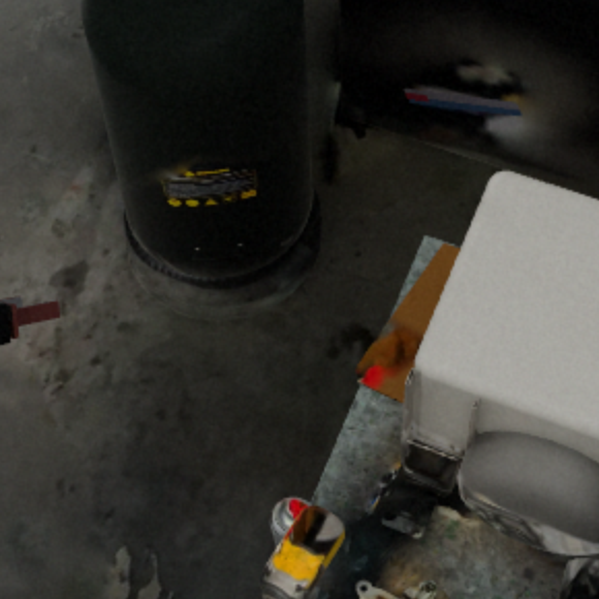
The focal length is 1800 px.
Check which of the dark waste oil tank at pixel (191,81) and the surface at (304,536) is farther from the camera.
The dark waste oil tank at pixel (191,81)
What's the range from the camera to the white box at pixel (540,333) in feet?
7.6 feet
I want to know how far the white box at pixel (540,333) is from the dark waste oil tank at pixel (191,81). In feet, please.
2.9 feet
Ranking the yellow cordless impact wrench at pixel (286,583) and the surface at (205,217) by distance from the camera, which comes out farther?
The surface at (205,217)
